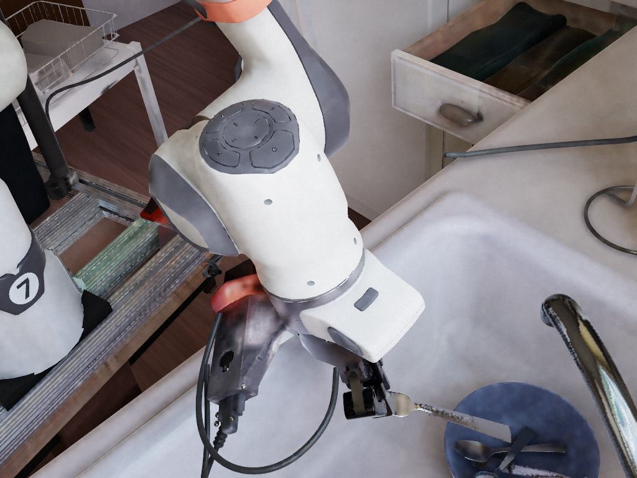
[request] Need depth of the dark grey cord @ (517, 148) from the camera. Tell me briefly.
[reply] 95.4 centimeters or so.
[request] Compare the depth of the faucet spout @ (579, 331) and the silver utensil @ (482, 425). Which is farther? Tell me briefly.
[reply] I'd go with the silver utensil.
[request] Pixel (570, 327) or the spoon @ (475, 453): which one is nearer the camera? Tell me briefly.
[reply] Closer: pixel (570, 327)
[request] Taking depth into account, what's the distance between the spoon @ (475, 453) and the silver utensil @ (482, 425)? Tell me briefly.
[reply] It's about 11.0 centimeters.
